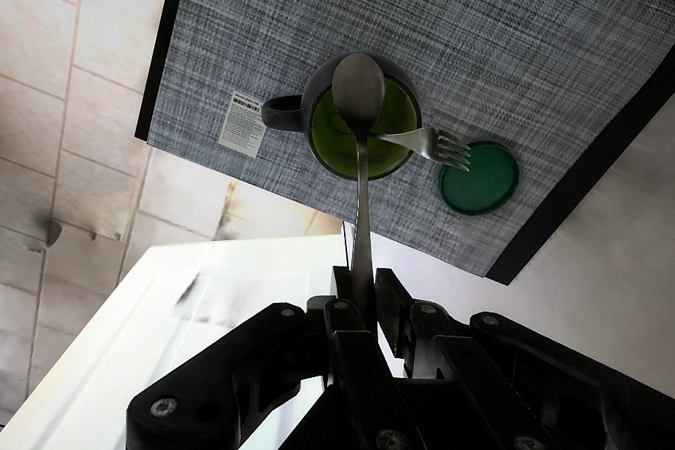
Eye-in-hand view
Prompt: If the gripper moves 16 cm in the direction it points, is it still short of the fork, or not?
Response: no

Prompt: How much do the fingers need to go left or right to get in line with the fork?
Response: The horizontal offset in the image from the tool tip to the fork is 6.7 cm right.

